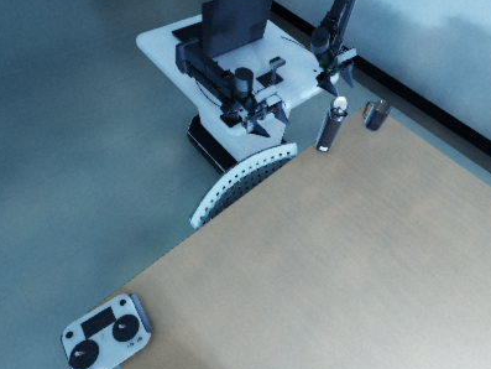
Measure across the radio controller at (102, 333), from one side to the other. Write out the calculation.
True size ≈ 14.6 cm
Edges: (90, 312), (120, 362)
Apparent size = sqrt((120 - 90)^2 + (362 - 312)^2) = 58 px
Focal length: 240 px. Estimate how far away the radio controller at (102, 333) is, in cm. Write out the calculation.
Distance = focal length * true size / apparent size = 240 * 14.6 / 58 = 60.4 cm
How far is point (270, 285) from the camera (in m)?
0.724
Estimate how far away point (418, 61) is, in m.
2.078
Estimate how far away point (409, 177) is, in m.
0.958
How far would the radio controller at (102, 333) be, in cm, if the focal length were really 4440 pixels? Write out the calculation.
Distance = focal length * true size / apparent size = 4440 * 14.6 / 58 = 1117.7 cm
